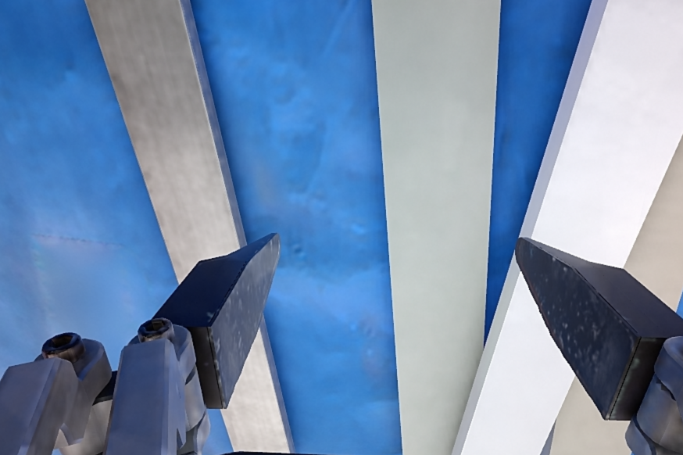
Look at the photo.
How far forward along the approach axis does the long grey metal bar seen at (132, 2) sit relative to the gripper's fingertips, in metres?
0.058 metres.

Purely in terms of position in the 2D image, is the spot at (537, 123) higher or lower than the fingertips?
Higher.

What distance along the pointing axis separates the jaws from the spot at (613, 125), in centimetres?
3.9 centimetres.

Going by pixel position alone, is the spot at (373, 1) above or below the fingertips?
Above.

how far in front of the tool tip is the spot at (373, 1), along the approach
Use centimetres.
5.5 centimetres.

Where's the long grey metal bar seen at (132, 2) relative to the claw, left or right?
Left.

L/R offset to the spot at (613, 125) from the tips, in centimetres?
8.3 centimetres to the right.

